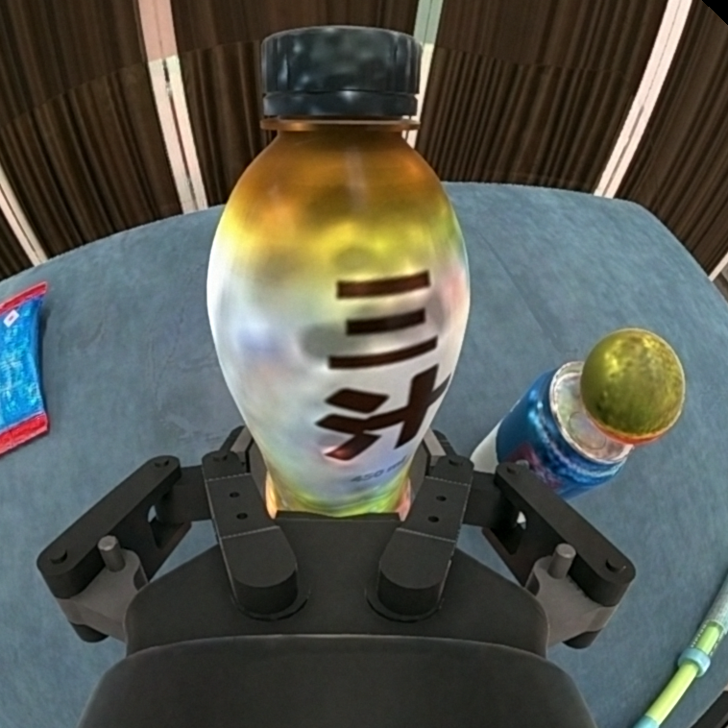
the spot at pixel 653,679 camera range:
5.8 inches
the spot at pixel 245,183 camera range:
2.5 inches
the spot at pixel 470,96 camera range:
28.0 inches
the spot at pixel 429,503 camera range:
3.1 inches
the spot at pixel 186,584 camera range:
2.2 inches
